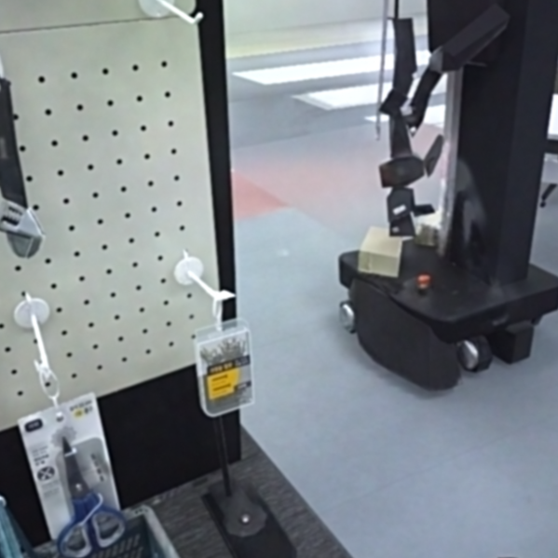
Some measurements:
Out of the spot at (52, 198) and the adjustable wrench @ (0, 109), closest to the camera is the adjustable wrench @ (0, 109).
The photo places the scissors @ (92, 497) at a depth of 67.9 cm.
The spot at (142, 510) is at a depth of 74.8 cm.
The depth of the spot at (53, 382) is 71.1 cm.
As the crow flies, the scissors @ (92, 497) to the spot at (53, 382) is 13.2 cm.
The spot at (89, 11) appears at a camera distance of 57.6 cm.
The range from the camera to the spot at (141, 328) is 73.9 cm.
